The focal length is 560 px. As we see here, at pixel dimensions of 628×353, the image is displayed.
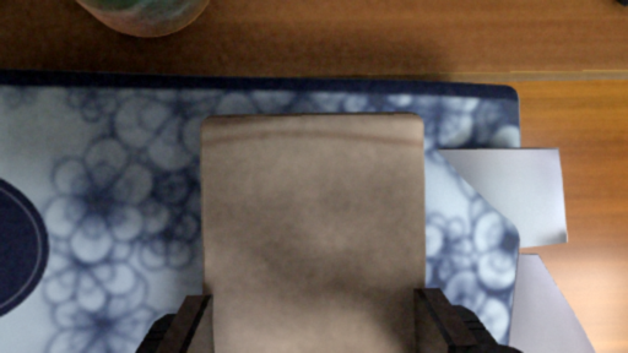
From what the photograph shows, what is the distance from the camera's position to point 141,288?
202mm

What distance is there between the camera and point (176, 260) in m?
0.202

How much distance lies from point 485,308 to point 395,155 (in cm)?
9.4

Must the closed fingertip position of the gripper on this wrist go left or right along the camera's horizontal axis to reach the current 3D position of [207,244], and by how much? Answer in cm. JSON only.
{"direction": "left", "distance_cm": 2.9}

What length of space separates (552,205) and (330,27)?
132mm

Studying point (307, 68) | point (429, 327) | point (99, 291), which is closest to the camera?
point (429, 327)

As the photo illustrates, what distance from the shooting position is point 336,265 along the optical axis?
0.150m

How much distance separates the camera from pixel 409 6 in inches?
10.63

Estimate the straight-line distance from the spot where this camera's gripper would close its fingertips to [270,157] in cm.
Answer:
4.8

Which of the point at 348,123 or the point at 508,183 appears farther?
the point at 508,183

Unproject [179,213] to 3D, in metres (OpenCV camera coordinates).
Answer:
(-0.049, 0.014, 0.202)

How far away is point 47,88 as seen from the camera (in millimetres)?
204

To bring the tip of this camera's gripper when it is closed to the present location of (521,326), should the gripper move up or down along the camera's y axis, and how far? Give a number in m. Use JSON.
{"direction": "down", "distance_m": 0.022}

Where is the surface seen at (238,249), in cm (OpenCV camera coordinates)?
(-2.0, 2.0, 15.0)

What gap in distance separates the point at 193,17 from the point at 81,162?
94 mm

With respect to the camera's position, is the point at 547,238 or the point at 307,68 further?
the point at 307,68

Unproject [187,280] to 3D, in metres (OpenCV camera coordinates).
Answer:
(-0.046, 0.038, 0.202)

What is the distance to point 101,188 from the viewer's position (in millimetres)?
202

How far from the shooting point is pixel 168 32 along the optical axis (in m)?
0.260

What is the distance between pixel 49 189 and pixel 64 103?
1.25 inches

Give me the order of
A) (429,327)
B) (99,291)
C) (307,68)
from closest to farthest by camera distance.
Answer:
(429,327) → (99,291) → (307,68)

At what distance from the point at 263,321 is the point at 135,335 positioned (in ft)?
0.250

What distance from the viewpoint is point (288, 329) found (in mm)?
148

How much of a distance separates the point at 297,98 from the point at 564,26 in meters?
0.152

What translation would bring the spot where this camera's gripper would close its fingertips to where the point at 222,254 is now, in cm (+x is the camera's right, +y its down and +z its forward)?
(-2.5, -2.0, 0.1)

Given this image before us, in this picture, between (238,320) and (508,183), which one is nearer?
(238,320)

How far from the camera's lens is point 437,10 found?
270 millimetres
